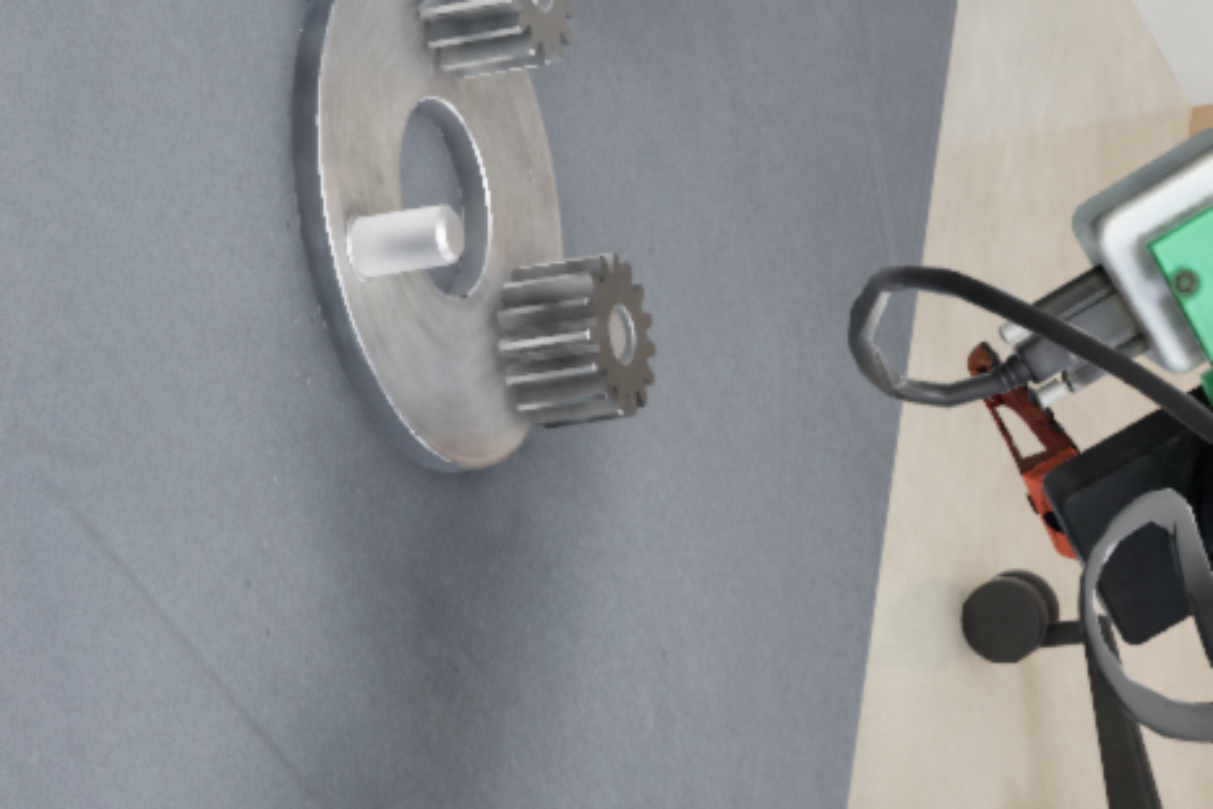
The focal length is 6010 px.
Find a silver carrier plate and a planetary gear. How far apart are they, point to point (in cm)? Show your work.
Silver carrier plate: at (413, 382), depth ≈ 148.4 cm
Planetary gear: at (559, 327), depth ≈ 152.6 cm
Difference across the image ≈ 4.0 cm
Depth difference = 152.6 - 148.4 = 4.2 cm
Total distance = sqrt(difference across the image^2 + depth difference^2) = sqrt(4.0^2 + 4.2^2) = 5.8 cm
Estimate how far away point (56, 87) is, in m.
1.355
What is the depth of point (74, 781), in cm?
132.7
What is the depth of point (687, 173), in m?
1.674
